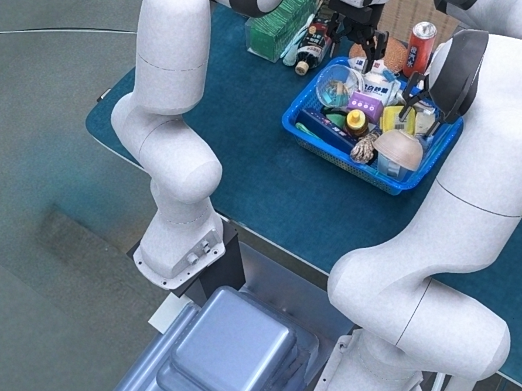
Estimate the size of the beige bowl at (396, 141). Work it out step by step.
Real span: about 10.2 cm
Opposite edges: (380, 135), (421, 159)
Span in pixels = sqrt((421 - 380)^2 + (159 - 135)^2) = 48 px
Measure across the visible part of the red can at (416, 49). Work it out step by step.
Real span: about 5.6 cm
Opposite edges: (407, 47), (429, 53)
Span in pixels = sqrt((429 - 407)^2 + (53 - 47)^2) = 23 px
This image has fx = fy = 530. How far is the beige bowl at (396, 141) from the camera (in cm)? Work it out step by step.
Depth = focal length * real span / span in pixels = 530 * 10.2 / 48 = 112.6 cm
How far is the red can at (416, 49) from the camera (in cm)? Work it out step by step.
Depth = focal length * real span / span in pixels = 530 * 5.6 / 23 = 129.0 cm
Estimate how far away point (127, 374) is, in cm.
146.7
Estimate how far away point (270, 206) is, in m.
1.255
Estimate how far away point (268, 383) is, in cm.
106.0
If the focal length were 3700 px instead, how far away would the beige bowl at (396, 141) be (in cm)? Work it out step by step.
Depth = focal length * real span / span in pixels = 3700 * 10.2 / 48 = 786.2 cm
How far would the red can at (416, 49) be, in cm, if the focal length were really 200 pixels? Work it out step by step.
Depth = focal length * real span / span in pixels = 200 * 5.6 / 23 = 48.7 cm
